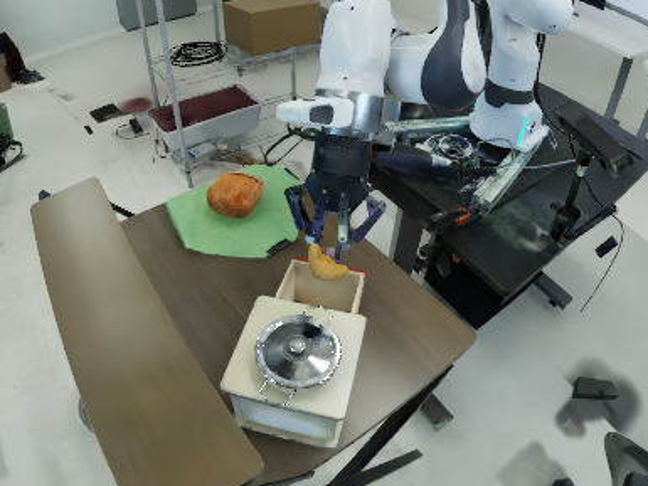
The picture puts the silver round cookware near (313, 342) at a depth of 481mm.
From the viewpoint of this photo, the orange plush toy near (320, 261) is 543mm away.
Measured from the camera, the closer of the orange rounded block near (233, 187) and the silver pot near (297, 392) is the silver pot.
The vector from the silver round cookware near (313, 342) to the surface at (27, 345) has a length of 1451mm.
The surface at (157, 274) is at a depth of 726mm.
Measured in 3D, the distance from the orange rounded block near (233, 187) to the orange plush toy near (320, 261) is 344mm.
Relative to the camera, the surface at (445, 120) sits at a depth of 1000mm.
Judging by eye, the surface at (27, 345) is 1337mm from the camera.
